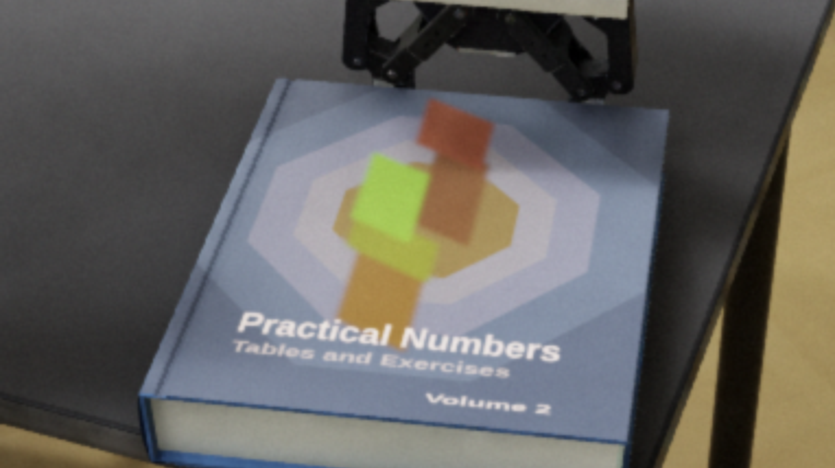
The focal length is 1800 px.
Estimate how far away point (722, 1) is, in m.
1.089
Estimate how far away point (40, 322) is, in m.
0.851
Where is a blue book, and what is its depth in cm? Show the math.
Pixel: (436, 346)
Endpoints: (197, 264), (648, 312)
Span in pixels = sqrt((648 - 197)**2 + (312 - 264)**2) = 454 px
Physical span ~ 20.7 cm
Depth = focal length * physical span / span in pixels = 1800 * 20.7 / 454 = 82.1 cm
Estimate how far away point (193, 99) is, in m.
0.997
